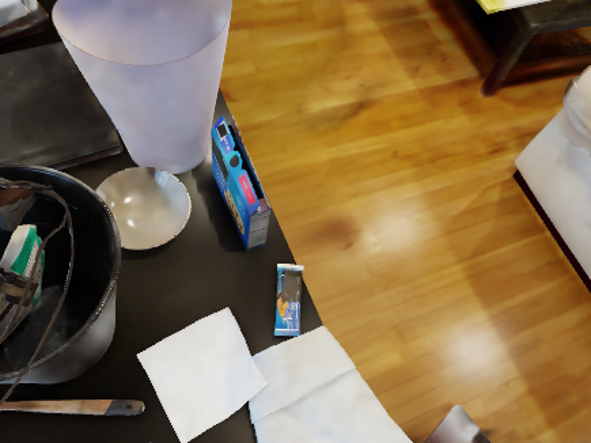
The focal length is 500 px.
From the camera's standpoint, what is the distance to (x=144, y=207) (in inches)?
37.88

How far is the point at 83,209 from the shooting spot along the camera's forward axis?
706mm

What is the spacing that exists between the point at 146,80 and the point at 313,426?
0.59 metres

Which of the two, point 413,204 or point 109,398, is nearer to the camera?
point 109,398

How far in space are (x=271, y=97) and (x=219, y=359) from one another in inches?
59.05

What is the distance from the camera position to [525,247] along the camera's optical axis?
1939 millimetres

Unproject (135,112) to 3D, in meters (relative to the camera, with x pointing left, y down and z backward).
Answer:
(0.251, -0.171, -0.811)

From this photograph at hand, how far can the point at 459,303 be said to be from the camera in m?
1.78

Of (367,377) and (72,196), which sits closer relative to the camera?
(72,196)

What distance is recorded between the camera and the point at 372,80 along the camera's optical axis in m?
2.27

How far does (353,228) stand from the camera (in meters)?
1.88

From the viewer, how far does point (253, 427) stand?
801 mm

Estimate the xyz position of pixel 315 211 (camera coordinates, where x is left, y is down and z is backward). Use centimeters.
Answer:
(-8.0, -3.8, -189.7)

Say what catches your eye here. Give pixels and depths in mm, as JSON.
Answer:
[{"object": "white translucent bin", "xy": [135, 72], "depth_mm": 729}, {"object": "white paper napkin", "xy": [204, 349], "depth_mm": 850}, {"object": "small blue cardboard box", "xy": [231, 163], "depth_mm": 860}]

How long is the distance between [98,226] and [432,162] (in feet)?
5.39

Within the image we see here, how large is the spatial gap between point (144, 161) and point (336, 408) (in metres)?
0.57

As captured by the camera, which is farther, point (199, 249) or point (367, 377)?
point (367, 377)

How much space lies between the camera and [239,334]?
2.806ft
